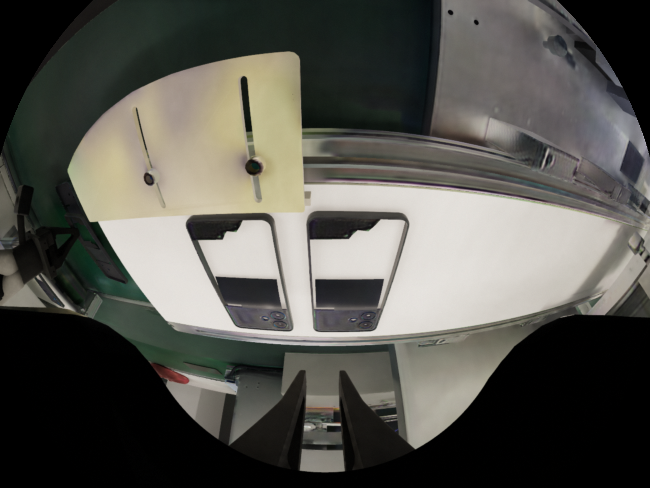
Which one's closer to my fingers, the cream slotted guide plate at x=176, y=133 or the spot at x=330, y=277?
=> spot at x=330, y=277
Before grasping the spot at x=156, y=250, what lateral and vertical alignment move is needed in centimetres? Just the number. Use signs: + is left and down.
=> [17.2, -4.5]
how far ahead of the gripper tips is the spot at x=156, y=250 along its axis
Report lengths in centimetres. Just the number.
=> 9.3
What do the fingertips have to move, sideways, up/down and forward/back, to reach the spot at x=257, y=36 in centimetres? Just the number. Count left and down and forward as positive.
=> [6.3, -25.5, 11.3]
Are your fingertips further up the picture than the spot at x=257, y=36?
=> no
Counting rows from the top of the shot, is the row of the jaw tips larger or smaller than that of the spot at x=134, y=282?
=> larger
